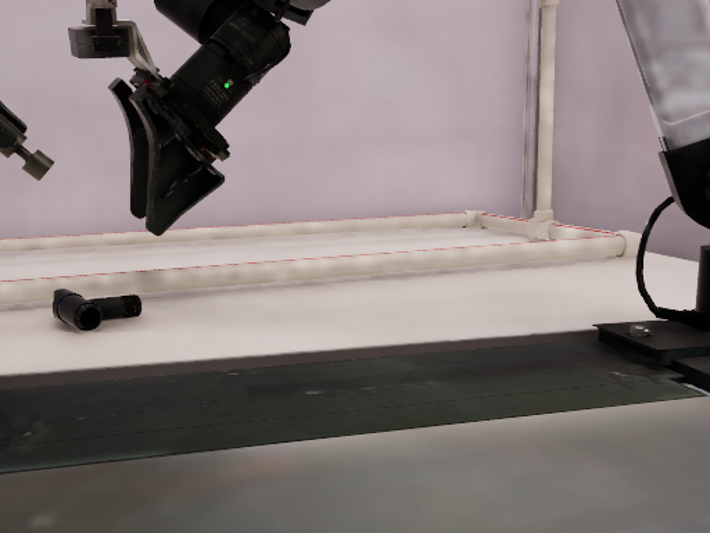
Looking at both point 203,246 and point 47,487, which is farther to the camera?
point 203,246

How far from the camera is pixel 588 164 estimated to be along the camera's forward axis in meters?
1.203

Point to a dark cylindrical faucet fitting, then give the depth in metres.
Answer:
(35,164), 0.629 metres

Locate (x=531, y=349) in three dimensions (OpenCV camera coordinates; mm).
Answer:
(128, 60, 517)

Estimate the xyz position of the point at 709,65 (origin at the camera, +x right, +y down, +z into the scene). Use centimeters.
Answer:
(24.0, -13.6, 48.5)

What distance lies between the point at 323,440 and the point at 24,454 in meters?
0.147

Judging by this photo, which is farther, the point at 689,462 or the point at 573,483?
the point at 689,462

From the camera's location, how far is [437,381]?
0.447 meters

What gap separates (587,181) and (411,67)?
0.366 meters

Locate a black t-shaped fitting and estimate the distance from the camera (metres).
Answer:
(72, 312), 0.561 metres

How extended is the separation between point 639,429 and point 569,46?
39.91 inches

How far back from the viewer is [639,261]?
1.737 ft

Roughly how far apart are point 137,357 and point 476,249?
0.466 meters

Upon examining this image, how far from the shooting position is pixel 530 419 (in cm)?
37.8

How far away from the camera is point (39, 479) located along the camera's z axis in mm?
305

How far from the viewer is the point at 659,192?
1.043m

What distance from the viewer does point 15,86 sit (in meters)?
1.080

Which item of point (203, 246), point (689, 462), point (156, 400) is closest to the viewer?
point (689, 462)

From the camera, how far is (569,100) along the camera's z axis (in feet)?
4.087
